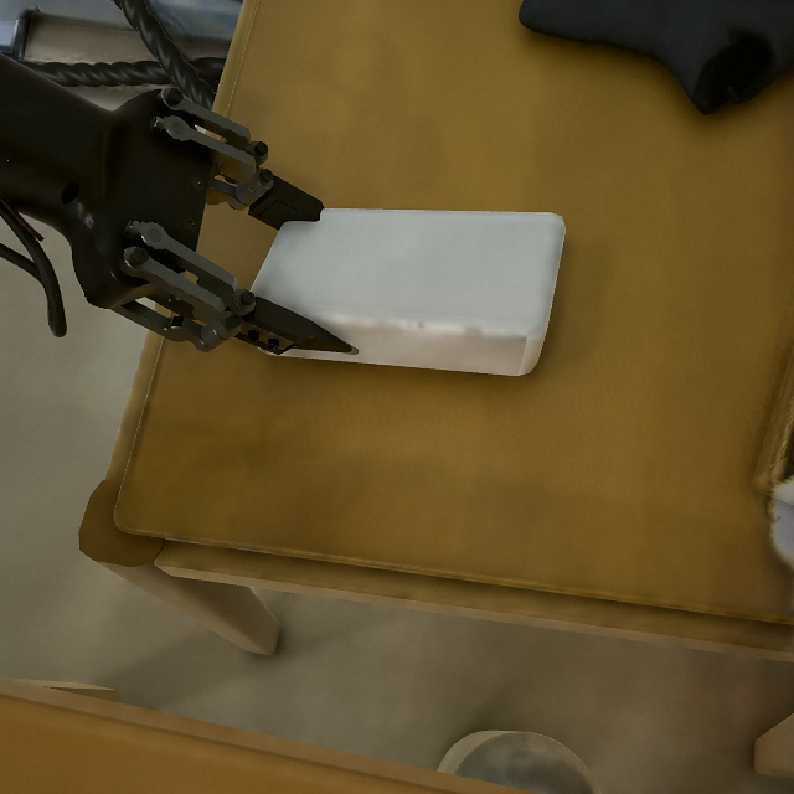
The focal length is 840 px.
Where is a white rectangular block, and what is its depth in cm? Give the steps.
Position in the image: (459, 304)
Edge pixels: (259, 270), (553, 296)
Apparent size = √((553 − 259)² + (296 − 270)²) = 295 px
Actual size ≈ 13.0 cm
Depth = focal length × actual size ÷ apparent size = 840 × 13.0 ÷ 295 = 37.0 cm
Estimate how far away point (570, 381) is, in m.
0.417
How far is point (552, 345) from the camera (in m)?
0.424
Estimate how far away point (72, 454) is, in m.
0.861
